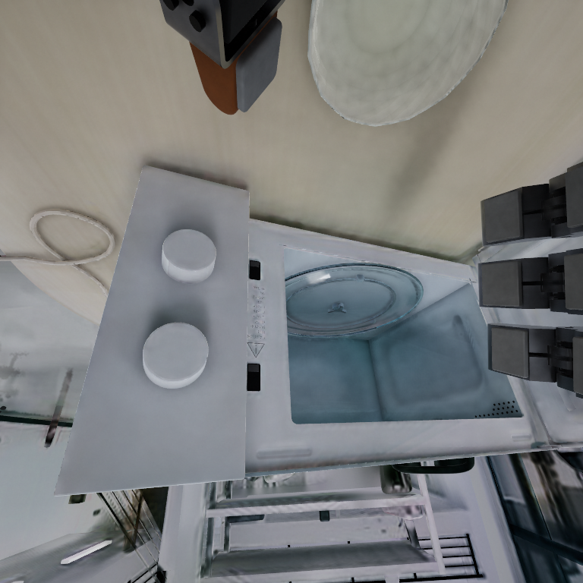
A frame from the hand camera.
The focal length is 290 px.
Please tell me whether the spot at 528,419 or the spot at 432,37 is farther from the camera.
spot at 528,419
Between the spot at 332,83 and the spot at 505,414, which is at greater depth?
spot at 505,414
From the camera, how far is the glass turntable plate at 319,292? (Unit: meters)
0.391
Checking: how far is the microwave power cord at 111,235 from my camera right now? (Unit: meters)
0.342
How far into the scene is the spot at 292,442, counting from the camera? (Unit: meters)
0.224
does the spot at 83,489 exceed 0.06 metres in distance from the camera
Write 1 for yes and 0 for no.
1
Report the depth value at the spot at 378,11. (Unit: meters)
0.178
